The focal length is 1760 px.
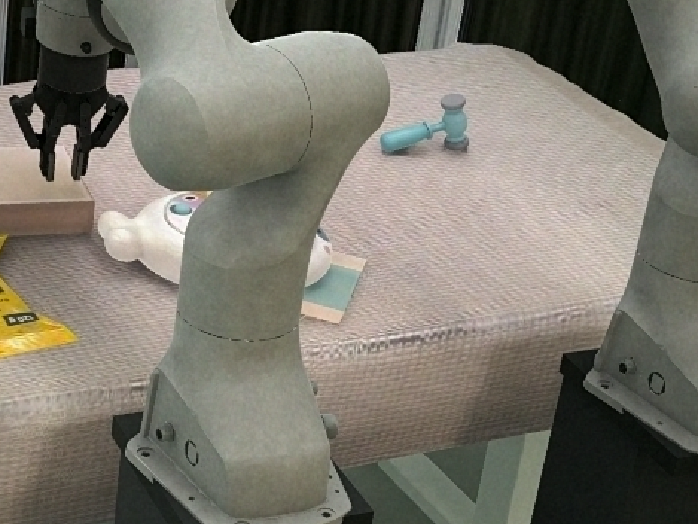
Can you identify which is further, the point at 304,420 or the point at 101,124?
the point at 101,124

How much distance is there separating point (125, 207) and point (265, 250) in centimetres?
62.3

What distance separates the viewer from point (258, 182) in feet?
4.96

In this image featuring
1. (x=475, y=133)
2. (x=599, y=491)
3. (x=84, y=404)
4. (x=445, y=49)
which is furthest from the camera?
(x=445, y=49)

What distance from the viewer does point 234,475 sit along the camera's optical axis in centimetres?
148.6

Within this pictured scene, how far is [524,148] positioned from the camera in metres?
2.40

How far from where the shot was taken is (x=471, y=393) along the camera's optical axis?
6.502 feet

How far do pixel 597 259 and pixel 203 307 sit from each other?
743 millimetres

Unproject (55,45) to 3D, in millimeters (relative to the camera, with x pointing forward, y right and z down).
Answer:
(1865, -312, -231)

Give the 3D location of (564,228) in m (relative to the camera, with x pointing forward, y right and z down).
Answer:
(2.183, 0.265, -0.041)

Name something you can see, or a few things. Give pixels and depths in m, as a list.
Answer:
- light blue hammer [454, 113]: 2.327 m

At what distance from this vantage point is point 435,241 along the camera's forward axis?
2099 millimetres

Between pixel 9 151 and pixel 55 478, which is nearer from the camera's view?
pixel 55 478

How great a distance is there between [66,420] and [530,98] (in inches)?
43.37

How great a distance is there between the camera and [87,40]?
1.86 meters

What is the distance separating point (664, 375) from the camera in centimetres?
174.7

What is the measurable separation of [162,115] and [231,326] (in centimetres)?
22.0

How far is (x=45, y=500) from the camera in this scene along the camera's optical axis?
1735mm
